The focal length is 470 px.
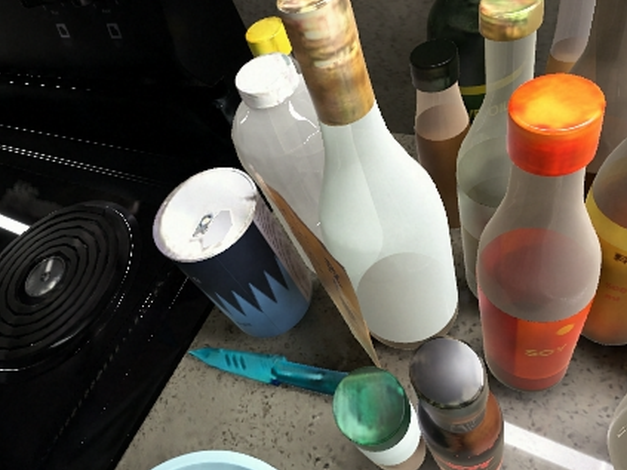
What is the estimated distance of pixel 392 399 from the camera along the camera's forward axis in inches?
10.06

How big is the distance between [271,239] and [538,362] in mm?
195

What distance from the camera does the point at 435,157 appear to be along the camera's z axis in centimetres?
36.0

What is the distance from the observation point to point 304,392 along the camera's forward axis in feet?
1.281

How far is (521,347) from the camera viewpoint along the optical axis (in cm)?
27.5

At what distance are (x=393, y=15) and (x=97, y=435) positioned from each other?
43.1 cm

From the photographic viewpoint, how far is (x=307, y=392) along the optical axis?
0.390 m

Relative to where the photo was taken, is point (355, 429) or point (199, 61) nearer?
point (355, 429)

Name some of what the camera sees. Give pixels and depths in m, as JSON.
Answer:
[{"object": "sauce bottle", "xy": [541, 304], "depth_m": 0.228}, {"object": "dark blue canister", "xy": [236, 240], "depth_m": 0.324}, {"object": "glass bottle", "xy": [366, 218], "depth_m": 0.262}]

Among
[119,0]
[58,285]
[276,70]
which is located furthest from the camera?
[58,285]

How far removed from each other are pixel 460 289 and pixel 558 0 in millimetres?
230

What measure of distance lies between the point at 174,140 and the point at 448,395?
409mm

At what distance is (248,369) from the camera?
40.7cm

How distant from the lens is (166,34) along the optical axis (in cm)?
35.3

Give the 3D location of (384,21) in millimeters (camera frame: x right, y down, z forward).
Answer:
(63, -191, 414)

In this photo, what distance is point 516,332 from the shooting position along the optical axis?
26.0cm

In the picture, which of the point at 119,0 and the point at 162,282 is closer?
the point at 119,0

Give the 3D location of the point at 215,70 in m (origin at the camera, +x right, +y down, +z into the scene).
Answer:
(-0.085, -0.143, 0.398)
